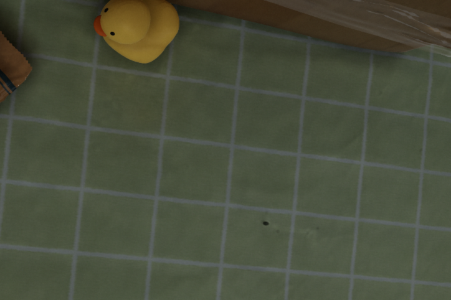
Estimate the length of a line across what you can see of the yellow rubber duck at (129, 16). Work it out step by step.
Real size ≈ 4.6 cm
Endpoints: (109, 1), (167, 45)
Size in pixels = √((167 - 109)² + (45 - 1)²) = 73 px
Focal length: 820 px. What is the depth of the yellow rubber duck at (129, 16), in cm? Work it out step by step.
Depth = focal length × real size / size in pixels = 820 × 4.6 / 73 = 51.7 cm
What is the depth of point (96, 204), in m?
0.51
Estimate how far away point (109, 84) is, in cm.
51.9
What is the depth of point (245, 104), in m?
0.55
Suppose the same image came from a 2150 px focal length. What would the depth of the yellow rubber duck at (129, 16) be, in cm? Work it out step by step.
Depth = focal length × real size / size in pixels = 2150 × 4.6 / 73 = 135.5 cm
